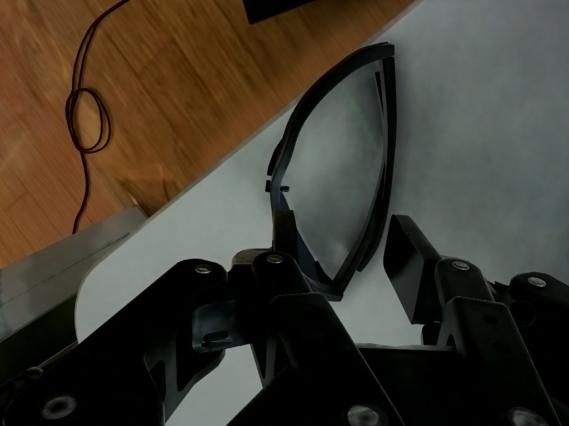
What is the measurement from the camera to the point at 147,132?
3.749 feet

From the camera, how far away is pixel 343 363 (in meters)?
0.079

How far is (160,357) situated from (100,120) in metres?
1.194

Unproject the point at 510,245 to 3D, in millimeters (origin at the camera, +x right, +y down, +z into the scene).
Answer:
(113, 16, 230)

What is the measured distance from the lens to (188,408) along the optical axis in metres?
0.360

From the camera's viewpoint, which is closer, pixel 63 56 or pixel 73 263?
pixel 73 263

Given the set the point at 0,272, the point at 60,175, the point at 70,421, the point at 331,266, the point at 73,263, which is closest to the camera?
the point at 70,421

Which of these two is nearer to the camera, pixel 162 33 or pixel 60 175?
pixel 162 33

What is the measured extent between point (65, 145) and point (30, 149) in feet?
0.439

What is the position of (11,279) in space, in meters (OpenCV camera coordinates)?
(-0.528, 0.130, 0.890)

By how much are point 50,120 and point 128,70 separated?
0.302 meters

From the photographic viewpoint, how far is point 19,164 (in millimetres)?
1332

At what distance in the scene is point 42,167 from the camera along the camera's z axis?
4.276 feet

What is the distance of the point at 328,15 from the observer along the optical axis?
908 millimetres

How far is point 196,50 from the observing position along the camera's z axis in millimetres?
1028

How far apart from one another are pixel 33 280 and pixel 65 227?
46.2cm

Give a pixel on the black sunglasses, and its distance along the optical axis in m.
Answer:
(366, 247), 0.243 m

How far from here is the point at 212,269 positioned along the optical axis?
0.115 m
